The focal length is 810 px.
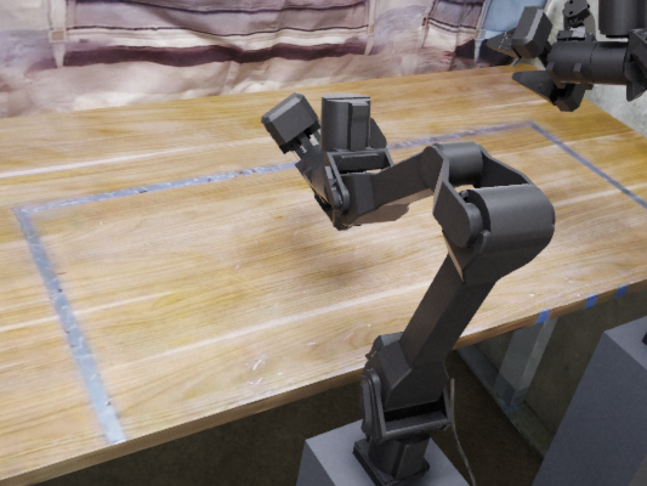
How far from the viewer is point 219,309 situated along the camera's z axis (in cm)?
108.5

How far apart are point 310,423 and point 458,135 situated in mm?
887

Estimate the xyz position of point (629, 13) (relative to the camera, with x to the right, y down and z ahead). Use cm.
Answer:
(38.8, -29.0, 102.2)

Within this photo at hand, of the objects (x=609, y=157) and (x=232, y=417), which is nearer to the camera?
(x=232, y=417)

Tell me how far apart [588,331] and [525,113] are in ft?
1.948

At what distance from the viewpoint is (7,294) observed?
104.9 centimetres

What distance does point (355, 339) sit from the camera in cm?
107.6

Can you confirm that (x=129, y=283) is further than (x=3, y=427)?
Yes

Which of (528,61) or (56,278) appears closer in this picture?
(56,278)

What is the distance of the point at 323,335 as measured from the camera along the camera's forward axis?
3.518 ft

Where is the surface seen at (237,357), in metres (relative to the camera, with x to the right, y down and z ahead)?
(-0.108, 0.143, 1.017)

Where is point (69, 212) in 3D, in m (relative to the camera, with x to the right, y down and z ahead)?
(-0.375, -0.046, 1.211)

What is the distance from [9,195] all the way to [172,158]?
0.895 ft

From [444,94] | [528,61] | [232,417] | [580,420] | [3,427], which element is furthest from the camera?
[528,61]

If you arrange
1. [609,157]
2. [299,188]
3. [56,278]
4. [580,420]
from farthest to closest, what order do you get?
1. [609,157]
2. [299,188]
3. [580,420]
4. [56,278]

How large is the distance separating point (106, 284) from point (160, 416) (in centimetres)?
24.2

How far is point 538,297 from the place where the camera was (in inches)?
47.68

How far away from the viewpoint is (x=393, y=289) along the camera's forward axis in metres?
1.174

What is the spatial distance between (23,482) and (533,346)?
1483 millimetres

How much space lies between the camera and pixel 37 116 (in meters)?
1.421

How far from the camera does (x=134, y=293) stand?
1.086 metres

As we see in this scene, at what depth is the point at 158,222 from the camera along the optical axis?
122.1 centimetres

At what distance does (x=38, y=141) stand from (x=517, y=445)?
1.437 m
